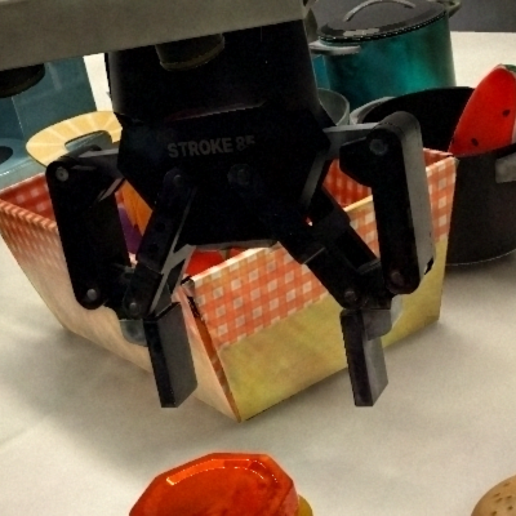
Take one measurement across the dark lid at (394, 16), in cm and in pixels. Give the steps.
True size ≈ 11.2 cm
Opposite edges: (316, 29), (444, 8)
Apparent size = √((444 − 316)² + (29 − 8)²) = 130 px
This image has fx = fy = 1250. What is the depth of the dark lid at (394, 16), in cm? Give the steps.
Depth = focal length × true size ÷ apparent size = 1250 × 11.2 ÷ 130 = 107.7 cm
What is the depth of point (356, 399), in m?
0.457
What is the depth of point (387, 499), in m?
0.568
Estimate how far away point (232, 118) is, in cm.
43.8
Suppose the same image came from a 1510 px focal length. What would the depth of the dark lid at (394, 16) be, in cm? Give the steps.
Depth = focal length × true size ÷ apparent size = 1510 × 11.2 ÷ 130 = 130.1 cm
